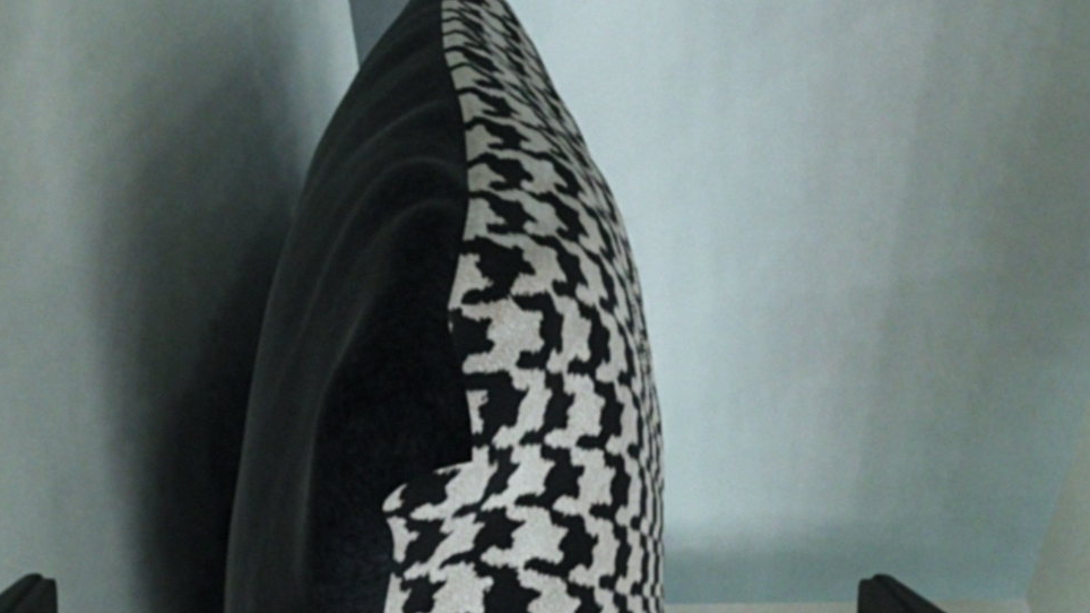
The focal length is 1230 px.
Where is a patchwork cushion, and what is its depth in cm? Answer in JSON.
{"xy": [390, 520], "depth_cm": 17.7}
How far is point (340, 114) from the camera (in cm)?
36.1
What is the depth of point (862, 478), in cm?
81.5
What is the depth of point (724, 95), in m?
0.641
